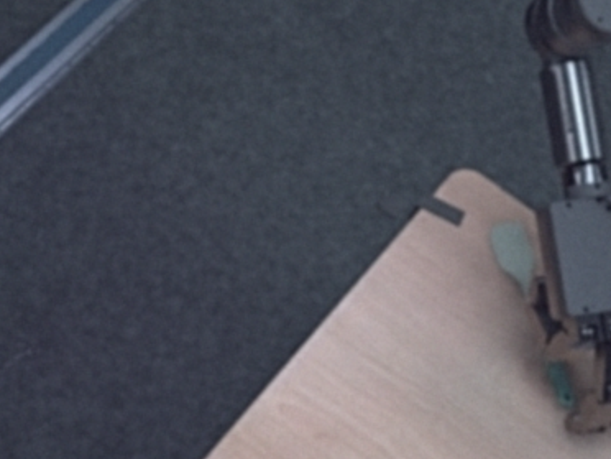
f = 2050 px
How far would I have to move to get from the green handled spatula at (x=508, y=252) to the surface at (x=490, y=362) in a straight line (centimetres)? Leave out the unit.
13
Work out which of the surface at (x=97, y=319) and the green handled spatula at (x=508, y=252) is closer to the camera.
green handled spatula at (x=508, y=252)
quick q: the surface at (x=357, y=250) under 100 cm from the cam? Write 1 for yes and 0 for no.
0
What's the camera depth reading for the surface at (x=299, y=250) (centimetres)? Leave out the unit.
270
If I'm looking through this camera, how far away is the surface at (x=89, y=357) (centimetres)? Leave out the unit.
254
